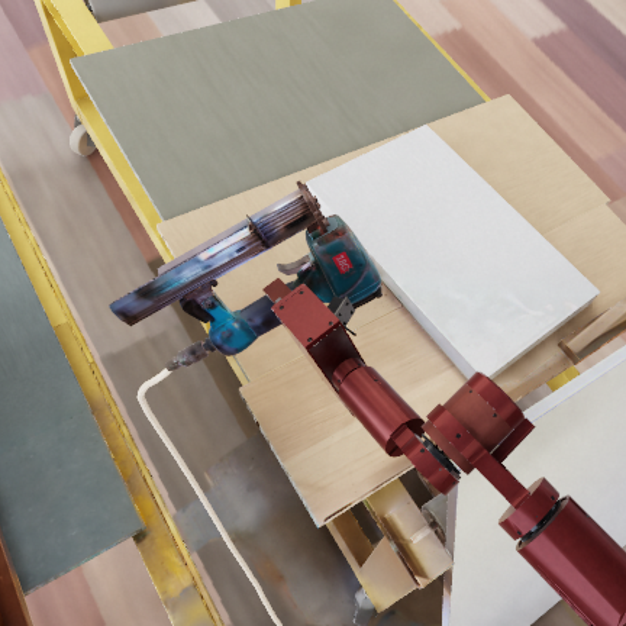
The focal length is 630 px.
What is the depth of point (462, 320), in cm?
91.5
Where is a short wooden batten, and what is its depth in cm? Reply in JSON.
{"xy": [578, 339], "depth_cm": 95.3}
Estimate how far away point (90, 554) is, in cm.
74.3
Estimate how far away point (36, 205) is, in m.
1.669
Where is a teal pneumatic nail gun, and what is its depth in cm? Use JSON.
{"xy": [180, 280], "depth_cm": 66.9}
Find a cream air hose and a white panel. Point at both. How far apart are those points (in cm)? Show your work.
Cream air hose: at (210, 512), depth ≈ 94.2 cm
White panel: at (491, 287), depth ≈ 95.3 cm
Offset across the image ≈ 53.9 cm
Depth offset = 95.3 - 94.2 = 1.1 cm
Straight-line distance = √(offset across the image² + depth offset²) = √(53.9² + 1.1²) = 53.9 cm
